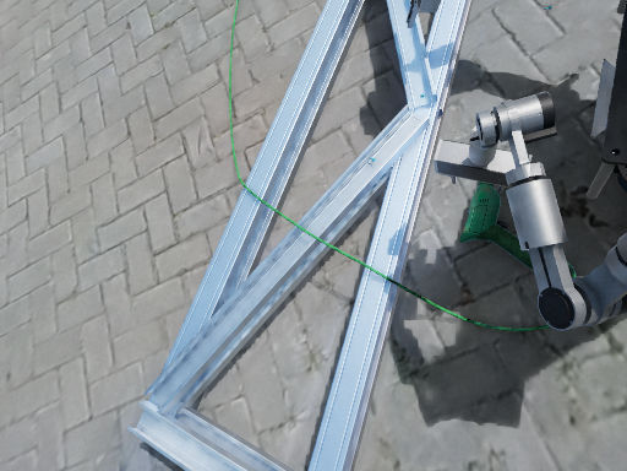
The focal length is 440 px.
The depth of the green power drill at (484, 229) is 41.3 inches.
The range from the camera to the spot at (475, 164) is 30.5 inches.
When the spot at (619, 144) and the spot at (270, 280) are compared by distance to the camera, the closer is the spot at (619, 144).
Looking through the camera, the spot at (584, 304) is about 22.8 inches away.
